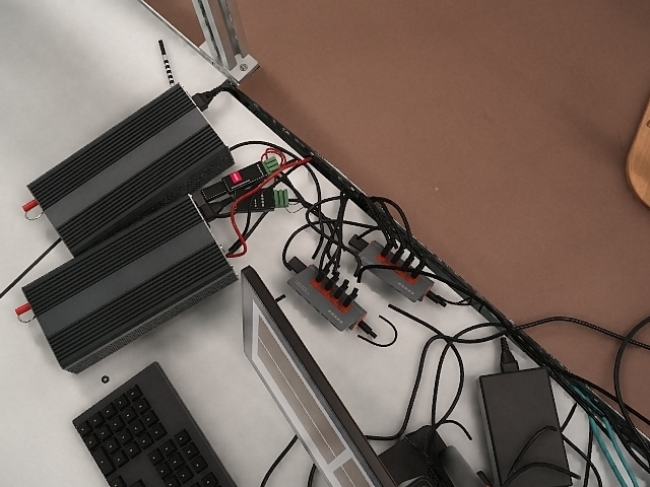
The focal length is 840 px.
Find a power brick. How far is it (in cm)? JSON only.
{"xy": [511, 404], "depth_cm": 99.7}
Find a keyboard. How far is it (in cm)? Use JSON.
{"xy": [153, 438], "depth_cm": 103.4}
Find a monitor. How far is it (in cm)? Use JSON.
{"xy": [296, 377], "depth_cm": 70.5}
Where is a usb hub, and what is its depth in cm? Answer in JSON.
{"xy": [399, 282], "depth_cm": 103.4}
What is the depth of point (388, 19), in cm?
117.7
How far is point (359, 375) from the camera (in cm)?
105.7
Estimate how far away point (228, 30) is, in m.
1.106
